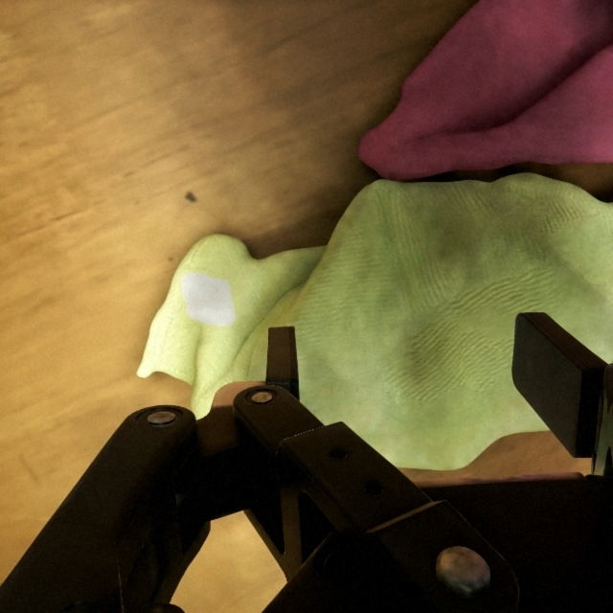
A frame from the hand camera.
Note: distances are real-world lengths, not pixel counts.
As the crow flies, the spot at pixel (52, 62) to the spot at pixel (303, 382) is 154 millimeters.
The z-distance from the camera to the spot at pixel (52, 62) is 228 millimeters.
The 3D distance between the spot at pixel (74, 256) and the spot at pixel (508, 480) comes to 210 millimeters.
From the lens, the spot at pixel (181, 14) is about 223 millimeters away.
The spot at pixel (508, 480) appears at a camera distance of 95 millimeters.
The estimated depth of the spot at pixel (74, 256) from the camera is 252 millimeters.
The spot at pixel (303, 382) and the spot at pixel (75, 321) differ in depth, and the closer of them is the spot at pixel (303, 382).
